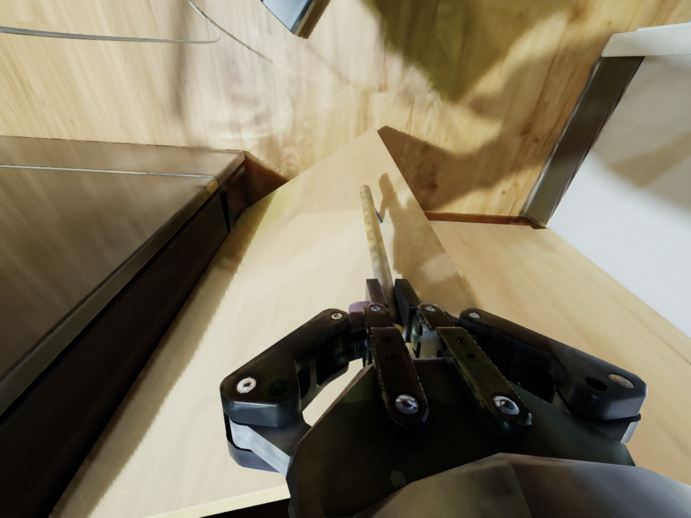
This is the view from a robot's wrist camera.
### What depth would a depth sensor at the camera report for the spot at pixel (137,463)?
Around 224 millimetres.

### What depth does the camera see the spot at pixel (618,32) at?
Around 612 millimetres.

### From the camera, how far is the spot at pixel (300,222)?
Around 426 millimetres.

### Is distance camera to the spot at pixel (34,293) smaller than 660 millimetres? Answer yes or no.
Yes.

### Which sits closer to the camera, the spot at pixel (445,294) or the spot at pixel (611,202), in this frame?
The spot at pixel (445,294).

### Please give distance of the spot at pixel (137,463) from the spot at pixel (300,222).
Around 321 millimetres.

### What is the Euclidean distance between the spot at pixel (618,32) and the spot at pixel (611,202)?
Around 387 millimetres.

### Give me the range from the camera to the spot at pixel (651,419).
Around 346 millimetres.

